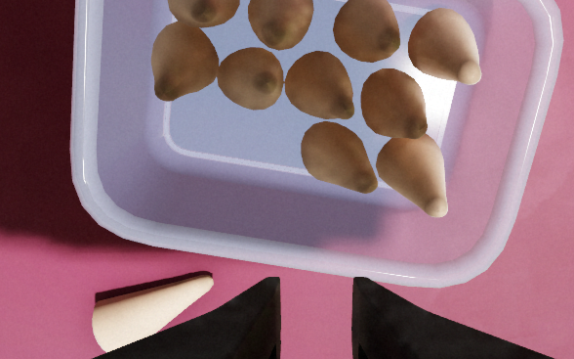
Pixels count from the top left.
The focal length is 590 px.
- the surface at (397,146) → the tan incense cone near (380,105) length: 1.8 centimetres
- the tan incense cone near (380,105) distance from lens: 14.9 centimetres
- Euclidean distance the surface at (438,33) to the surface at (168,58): 6.7 centimetres
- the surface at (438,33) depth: 14.4 centimetres
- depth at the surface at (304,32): 15.4 centimetres
